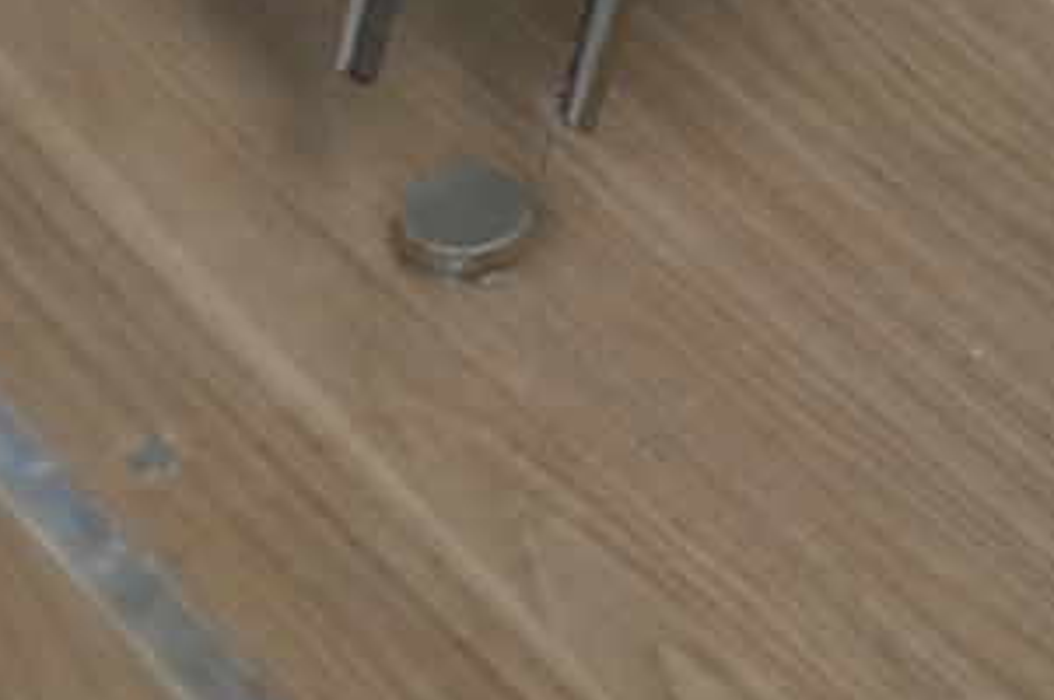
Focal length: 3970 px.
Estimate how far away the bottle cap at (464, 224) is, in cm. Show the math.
Actual size ~ 3.7 cm
Endpoints: (403, 224), (531, 224)
Size in pixels = 531 - 403 = 128 px
Depth = focal length * actual size / size in pixels = 3970 * 3.7 / 128 = 114.8 cm
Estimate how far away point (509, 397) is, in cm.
111.6
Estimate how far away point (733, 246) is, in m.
1.16
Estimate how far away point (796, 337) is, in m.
1.13
